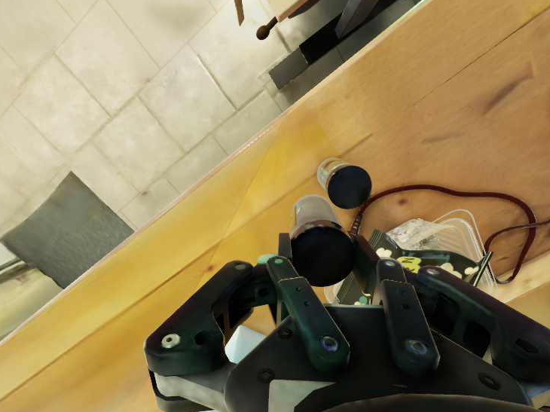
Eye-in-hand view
The distance from the camera to the power cord located at 527,244 is 35 cm.
The point at 67,48 has a depth from the camera of 114 cm.
By my estimate, the point at 309,86 is 114 cm from the camera.
The segment joining the power cord located at 527,244 and the point at 93,256 has a length of 175 cm.
